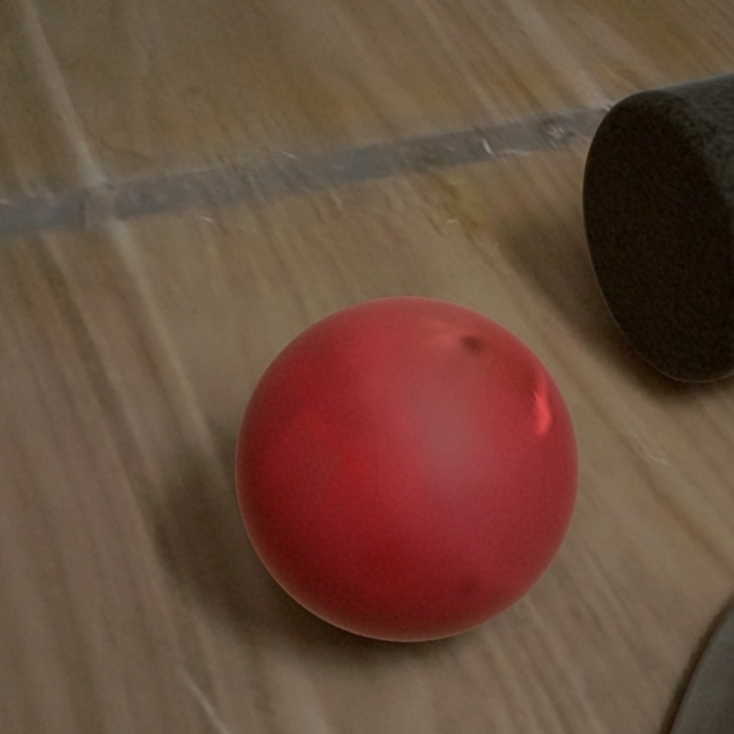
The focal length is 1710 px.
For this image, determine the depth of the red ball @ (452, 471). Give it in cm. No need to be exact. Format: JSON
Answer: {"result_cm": 35}
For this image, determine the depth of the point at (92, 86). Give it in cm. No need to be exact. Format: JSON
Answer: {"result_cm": 57}
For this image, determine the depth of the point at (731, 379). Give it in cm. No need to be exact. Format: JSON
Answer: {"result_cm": 47}
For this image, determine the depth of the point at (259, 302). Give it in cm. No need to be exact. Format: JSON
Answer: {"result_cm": 49}
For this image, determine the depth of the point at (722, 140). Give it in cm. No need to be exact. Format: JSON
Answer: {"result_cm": 42}
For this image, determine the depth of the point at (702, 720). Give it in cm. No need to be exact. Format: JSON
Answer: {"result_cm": 38}
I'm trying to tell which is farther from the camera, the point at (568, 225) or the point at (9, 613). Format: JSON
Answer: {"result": "point at (568, 225)"}
